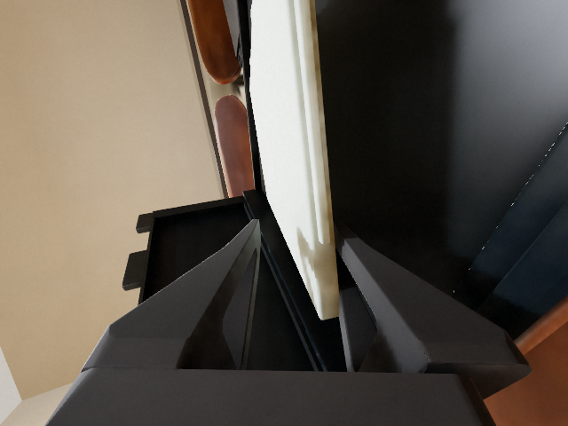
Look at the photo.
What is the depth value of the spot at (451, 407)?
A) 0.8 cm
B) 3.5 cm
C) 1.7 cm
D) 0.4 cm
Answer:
B
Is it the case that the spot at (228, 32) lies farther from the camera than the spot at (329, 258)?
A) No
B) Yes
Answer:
B
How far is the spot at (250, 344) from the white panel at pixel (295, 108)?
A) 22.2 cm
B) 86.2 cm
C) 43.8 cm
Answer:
A
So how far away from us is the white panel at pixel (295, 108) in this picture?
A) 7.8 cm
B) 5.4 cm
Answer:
A
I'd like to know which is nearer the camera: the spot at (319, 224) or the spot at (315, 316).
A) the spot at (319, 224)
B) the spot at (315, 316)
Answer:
A
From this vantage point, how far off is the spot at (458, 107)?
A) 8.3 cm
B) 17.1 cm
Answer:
A
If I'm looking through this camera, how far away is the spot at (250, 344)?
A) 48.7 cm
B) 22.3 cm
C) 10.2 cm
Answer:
B
